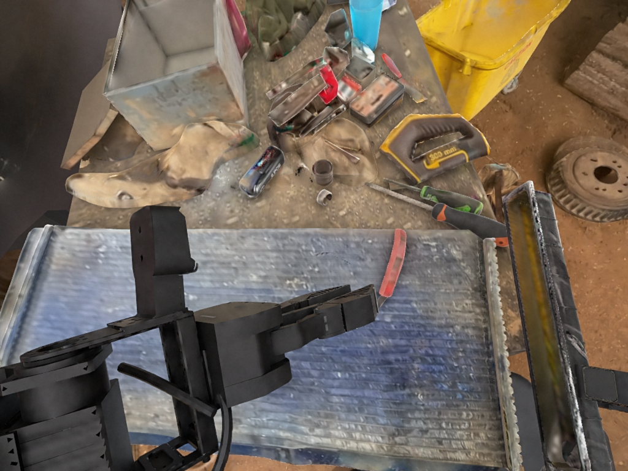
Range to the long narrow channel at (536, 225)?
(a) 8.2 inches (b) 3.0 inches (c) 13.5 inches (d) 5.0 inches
c
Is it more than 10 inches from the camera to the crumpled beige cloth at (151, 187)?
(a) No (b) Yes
b
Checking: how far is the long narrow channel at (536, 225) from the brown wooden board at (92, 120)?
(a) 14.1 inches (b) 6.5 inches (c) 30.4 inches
c
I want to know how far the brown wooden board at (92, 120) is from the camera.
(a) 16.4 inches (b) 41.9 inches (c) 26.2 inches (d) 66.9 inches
c
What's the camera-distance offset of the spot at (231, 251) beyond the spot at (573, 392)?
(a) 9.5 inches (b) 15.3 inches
a
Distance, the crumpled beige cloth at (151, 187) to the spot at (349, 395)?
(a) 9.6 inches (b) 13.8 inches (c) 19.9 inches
c
